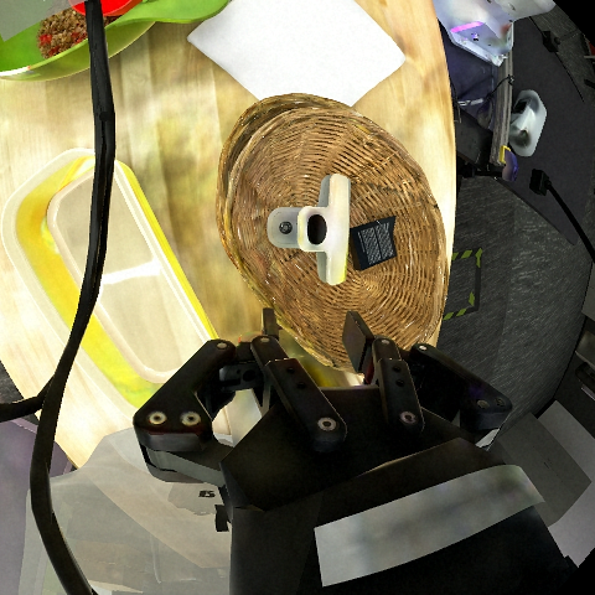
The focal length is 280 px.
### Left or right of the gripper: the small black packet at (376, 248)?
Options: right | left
right

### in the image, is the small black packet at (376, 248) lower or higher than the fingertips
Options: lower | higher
higher

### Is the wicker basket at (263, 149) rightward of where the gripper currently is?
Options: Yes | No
No

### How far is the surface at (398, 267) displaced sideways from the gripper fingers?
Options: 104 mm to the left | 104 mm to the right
104 mm to the right

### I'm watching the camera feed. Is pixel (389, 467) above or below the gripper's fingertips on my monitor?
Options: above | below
below

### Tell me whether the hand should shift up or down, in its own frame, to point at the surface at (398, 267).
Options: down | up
up

